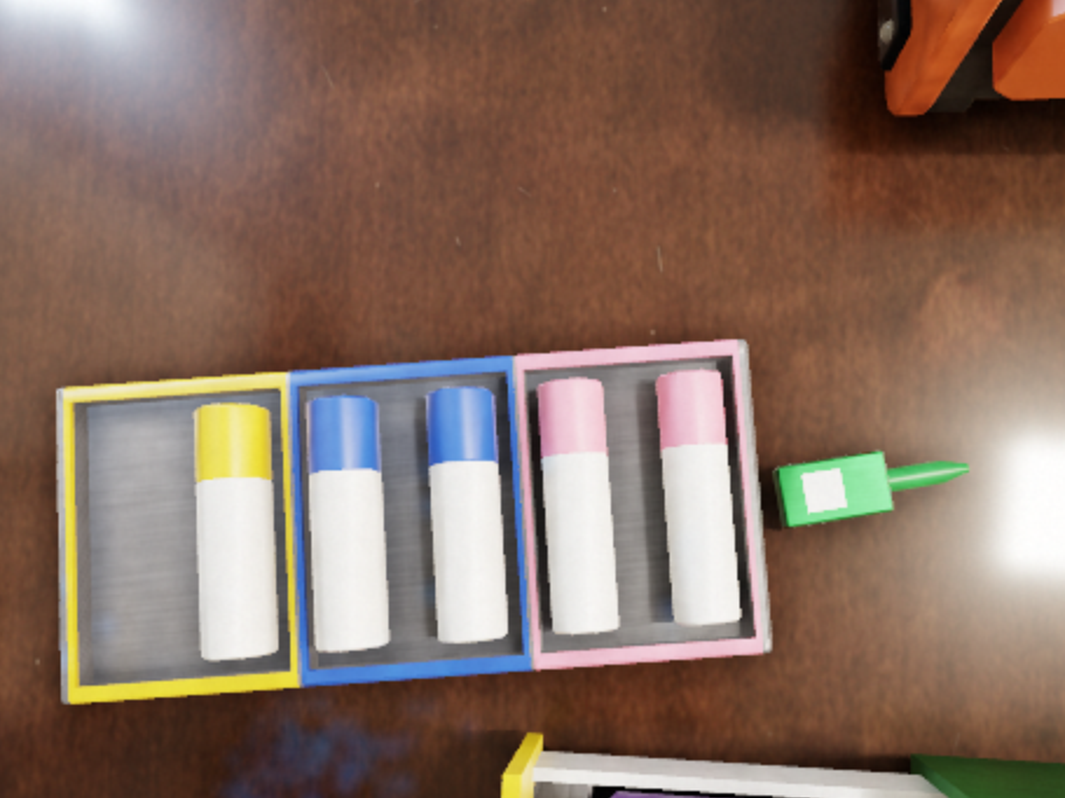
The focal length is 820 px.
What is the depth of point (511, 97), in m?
0.228
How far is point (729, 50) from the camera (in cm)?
22.9
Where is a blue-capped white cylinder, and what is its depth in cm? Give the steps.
Pixel: (359, 567)
Edge pixels: (342, 395), (352, 650)
Apparent size = √((352 - 342)² + (650 - 395)²) = 255 px
True size ≈ 6.1 cm
Distance from the camera = focal length × true size / apparent size = 820 × 6.1 / 255 = 19.6 cm
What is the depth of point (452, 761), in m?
0.214
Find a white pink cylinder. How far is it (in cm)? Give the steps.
Pixel: (586, 553)
Edge pixels: (570, 379), (586, 633)
Apparent size = √((586 - 570)² + (633 - 379)²) = 255 px
True size ≈ 6.2 cm
Distance from the camera = focal length × true size / apparent size = 820 × 6.2 / 255 = 19.9 cm
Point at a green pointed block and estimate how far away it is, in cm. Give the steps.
Pixel: (864, 492)
Edge pixels: (777, 498), (968, 466)
Apparent size = √((968 - 777)² + (498 - 466)²) = 194 px
True size ≈ 5.1 cm
Distance from the camera = focal length × true size / apparent size = 820 × 5.1 / 194 = 21.6 cm
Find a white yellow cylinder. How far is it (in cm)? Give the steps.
Pixel: (235, 504)
Edge pixels: (232, 402), (239, 657)
Apparent size = √((239 - 232)² + (657 - 402)²) = 255 px
True size ≈ 6.2 cm
Distance from the camera = focal length × true size / apparent size = 820 × 6.2 / 255 = 19.9 cm
